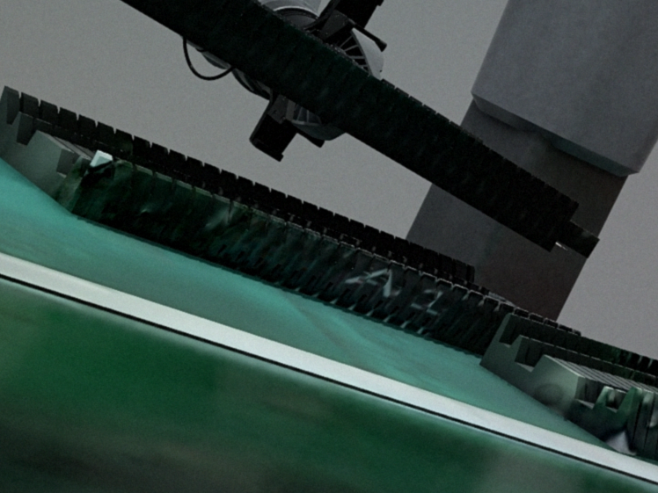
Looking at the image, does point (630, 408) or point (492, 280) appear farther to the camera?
point (492, 280)

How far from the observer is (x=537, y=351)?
1338mm

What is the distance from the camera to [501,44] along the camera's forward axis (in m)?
1.681

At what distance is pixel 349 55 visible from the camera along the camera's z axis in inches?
57.29

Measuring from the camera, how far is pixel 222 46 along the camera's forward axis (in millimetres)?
1236

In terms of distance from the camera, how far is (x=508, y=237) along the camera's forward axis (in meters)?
1.667

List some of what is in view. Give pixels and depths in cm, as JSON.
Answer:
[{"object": "slotted rack", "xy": [572, 381], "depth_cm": 128.8}, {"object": "black rack", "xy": [328, 87], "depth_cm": 128.7}]

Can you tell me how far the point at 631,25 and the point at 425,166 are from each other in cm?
35.6

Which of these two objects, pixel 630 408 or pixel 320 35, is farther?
pixel 320 35

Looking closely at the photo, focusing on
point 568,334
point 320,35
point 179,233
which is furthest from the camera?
point 320,35

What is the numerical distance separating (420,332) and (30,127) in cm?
29.4

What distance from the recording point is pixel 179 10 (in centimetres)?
121.1

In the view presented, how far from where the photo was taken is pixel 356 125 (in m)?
1.310

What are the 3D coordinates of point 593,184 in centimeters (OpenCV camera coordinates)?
(22.0, -5.1, 169.8)

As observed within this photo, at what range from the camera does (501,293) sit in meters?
1.685

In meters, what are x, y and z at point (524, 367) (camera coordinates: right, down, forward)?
(0.126, 0.078, 1.317)

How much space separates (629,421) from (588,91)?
446 mm

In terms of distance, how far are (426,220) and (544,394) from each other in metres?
0.434
